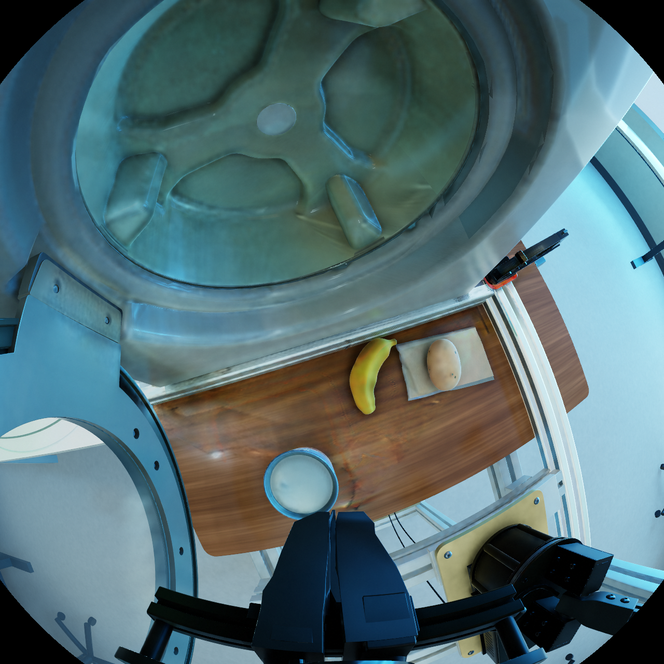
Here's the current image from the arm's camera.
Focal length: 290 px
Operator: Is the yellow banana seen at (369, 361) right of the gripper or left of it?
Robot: I'd say right.
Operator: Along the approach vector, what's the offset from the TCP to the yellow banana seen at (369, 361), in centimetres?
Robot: Roughly 22.0 cm.
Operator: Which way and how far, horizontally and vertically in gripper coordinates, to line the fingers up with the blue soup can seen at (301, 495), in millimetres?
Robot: The gripper should go 25 mm to the left and 86 mm down.
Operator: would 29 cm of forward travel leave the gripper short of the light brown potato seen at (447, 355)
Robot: no
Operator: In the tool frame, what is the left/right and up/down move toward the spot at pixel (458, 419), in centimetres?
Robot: To center the spot at pixel (458, 419) on the tool axis, the gripper moves 15.3 cm to the right and 7.1 cm down.
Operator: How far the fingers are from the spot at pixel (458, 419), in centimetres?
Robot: Distance is 27.5 cm.
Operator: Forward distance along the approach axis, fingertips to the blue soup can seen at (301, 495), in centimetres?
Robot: Something like 11.6 cm.
